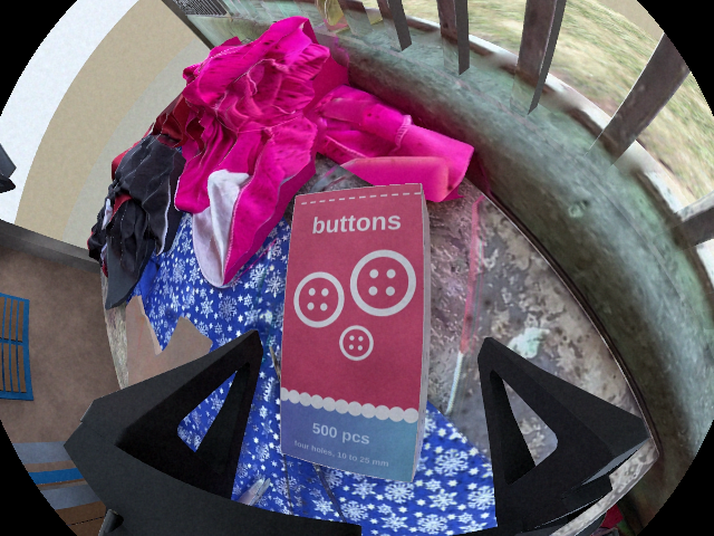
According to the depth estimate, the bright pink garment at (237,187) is 10 inches from the camera.
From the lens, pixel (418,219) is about 6 inches away.
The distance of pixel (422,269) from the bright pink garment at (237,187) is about 8 inches.
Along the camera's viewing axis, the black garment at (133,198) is 12 inches out.
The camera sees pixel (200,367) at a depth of 3 inches.
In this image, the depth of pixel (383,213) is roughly 6 inches.
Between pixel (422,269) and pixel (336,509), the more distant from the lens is pixel (336,509).
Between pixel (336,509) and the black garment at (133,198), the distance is 19 inches.
